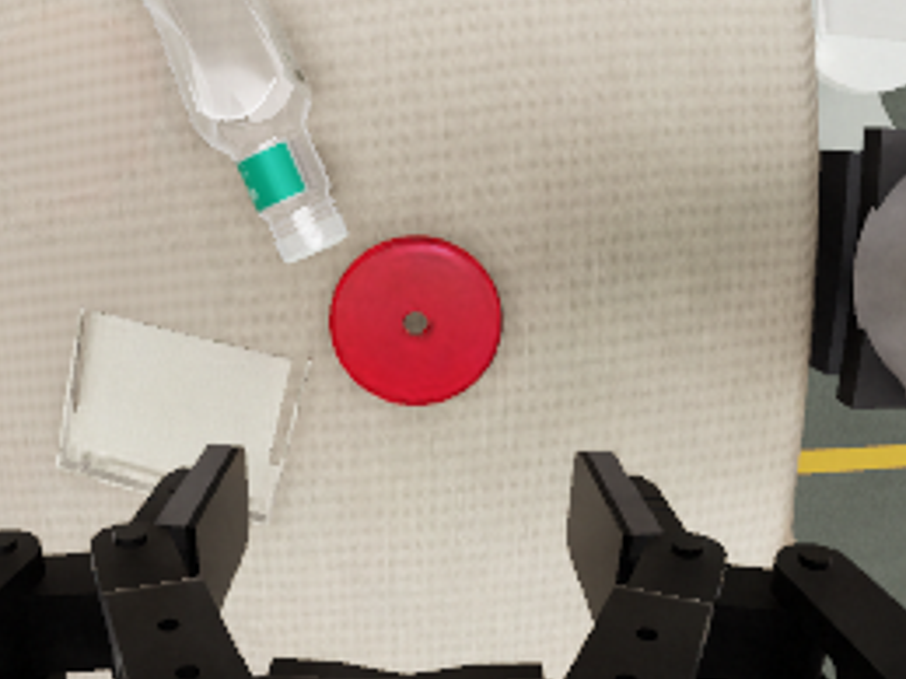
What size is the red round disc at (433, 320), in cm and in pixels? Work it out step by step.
True size ≈ 9.6 cm
Edges: (329, 320), (503, 320)
Size in pixels = 503 - 329 = 174 px
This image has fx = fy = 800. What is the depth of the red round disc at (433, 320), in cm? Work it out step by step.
Distance = focal length · true size / size in pixels = 800 · 9.6 / 174 = 44.1 cm
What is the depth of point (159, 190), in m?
0.448
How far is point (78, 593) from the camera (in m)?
0.101
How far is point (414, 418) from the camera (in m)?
0.459
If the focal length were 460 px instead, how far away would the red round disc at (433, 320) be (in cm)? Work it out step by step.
Distance = focal length · true size / size in pixels = 460 · 9.6 / 174 = 25.4 cm
